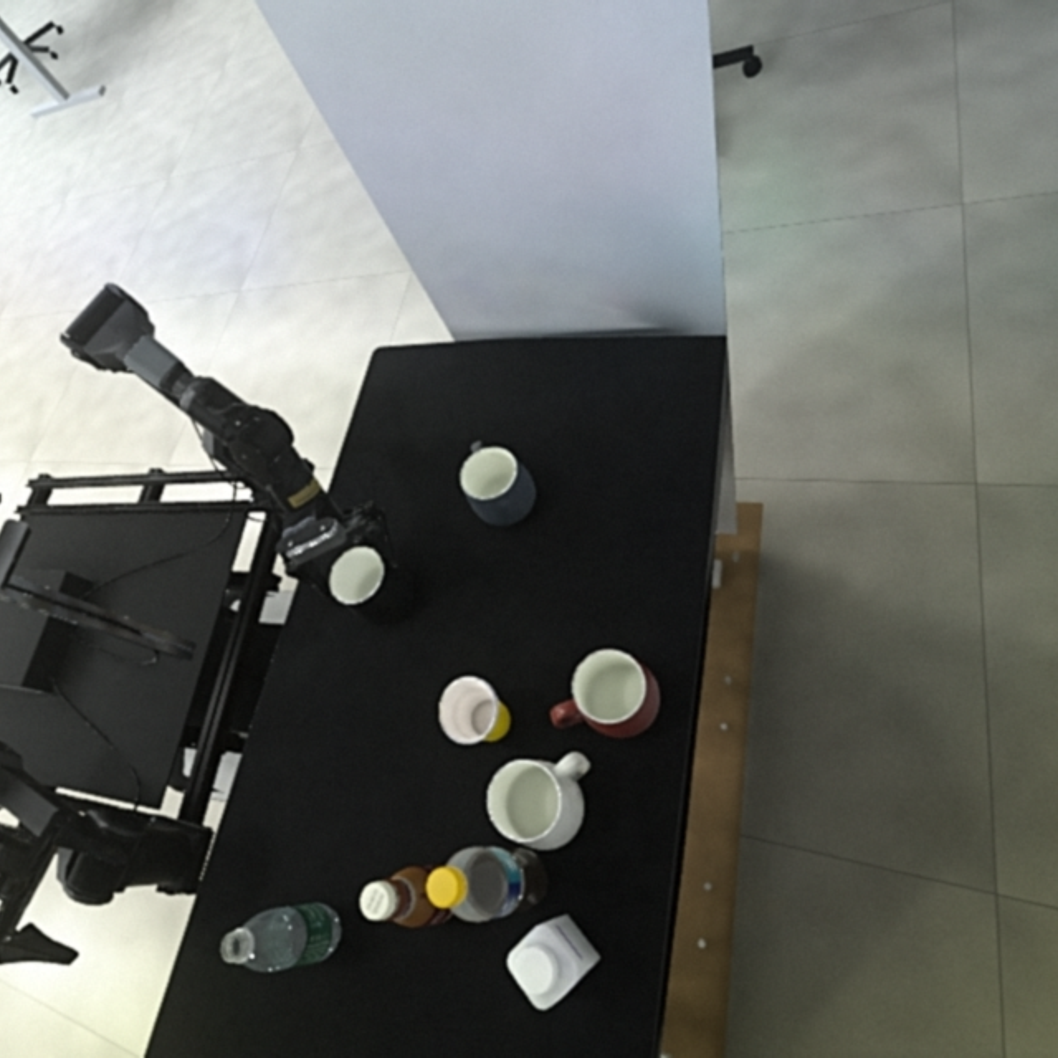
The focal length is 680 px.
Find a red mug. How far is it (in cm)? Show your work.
Pixel: (610, 695)
Edge pixels: (572, 686), (659, 701)
Apparent size = √((659 - 572)² + (701 - 686)²) = 88 px
Physical size ≈ 9.6 cm
Depth = focal length · physical size / apparent size = 680 · 9.6 / 88 = 74.2 cm
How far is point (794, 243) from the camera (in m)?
1.858
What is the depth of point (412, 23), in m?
0.676
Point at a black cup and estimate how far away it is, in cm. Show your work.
Pixel: (389, 586)
Edge pixels: (339, 557), (406, 613)
Apparent size = √((406 - 339)² + (613 - 557)²) = 87 px
Physical size ≈ 12.4 cm
Depth = focal length · physical size / apparent size = 680 · 12.4 / 87 = 96.9 cm
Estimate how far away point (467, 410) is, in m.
1.082
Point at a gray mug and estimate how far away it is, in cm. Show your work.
Pixel: (481, 476)
Edge pixels: (469, 459), (525, 515)
Apparent size = √((525 - 469)² + (515 - 459)²) = 79 px
Physical size ≈ 11.0 cm
Depth = focal length · physical size / apparent size = 680 · 11.0 / 79 = 94.7 cm
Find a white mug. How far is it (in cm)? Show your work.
Pixel: (546, 814)
Edge pixels: (487, 800), (583, 800)
Apparent size = 583 - 487 = 96 px
Physical size ≈ 10.9 cm
Depth = focal length · physical size / apparent size = 680 · 10.9 / 96 = 77.2 cm
